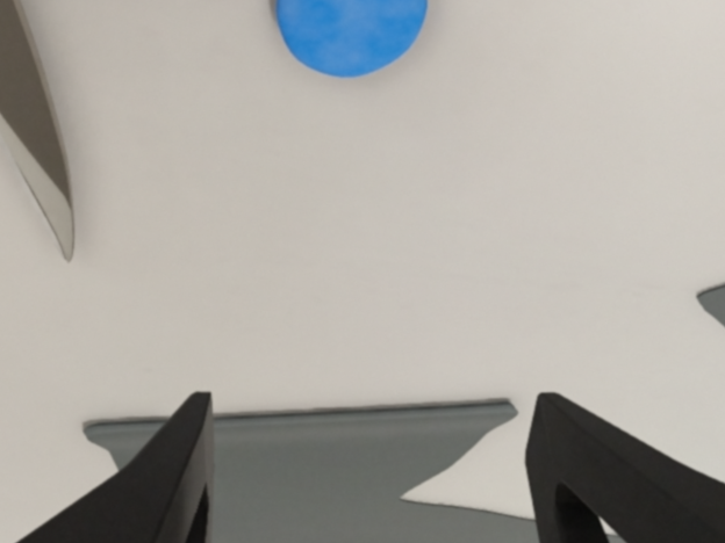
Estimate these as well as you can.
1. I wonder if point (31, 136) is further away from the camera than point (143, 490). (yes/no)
yes
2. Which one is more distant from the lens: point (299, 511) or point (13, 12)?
point (299, 511)
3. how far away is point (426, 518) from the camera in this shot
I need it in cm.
42.8
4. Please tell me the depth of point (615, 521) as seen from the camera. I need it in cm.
10.9
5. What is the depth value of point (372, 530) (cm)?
43.8
